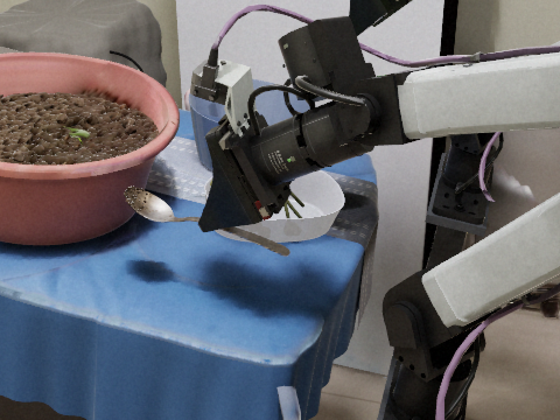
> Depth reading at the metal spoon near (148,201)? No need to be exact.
0.94 meters
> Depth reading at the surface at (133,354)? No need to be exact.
0.92 meters
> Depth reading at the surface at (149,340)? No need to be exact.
0.91 meters
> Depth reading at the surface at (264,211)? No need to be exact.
0.85 meters
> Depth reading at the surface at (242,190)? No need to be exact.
0.85 meters
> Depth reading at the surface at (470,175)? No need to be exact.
1.22 meters
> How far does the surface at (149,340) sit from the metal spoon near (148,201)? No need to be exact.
0.15 meters
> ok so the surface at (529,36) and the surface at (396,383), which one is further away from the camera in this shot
The surface at (529,36)
